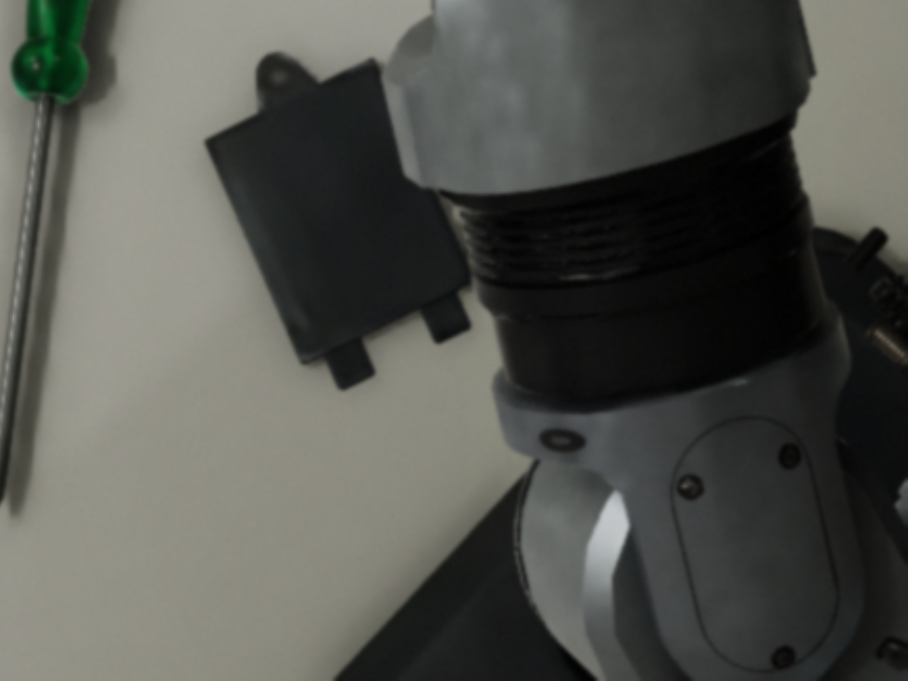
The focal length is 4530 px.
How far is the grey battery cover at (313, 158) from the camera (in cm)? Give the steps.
Actual size ≈ 7.2 cm
Edge pixels: (266, 55), (389, 323)
Size in pixels = √((389 - 266)² + (323 - 55)²) = 295 px
Depth = focal length × actual size / size in pixels = 4530 × 7.2 / 295 = 110.6 cm
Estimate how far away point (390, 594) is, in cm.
101.8
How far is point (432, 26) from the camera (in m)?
0.761
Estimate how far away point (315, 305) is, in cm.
104.4
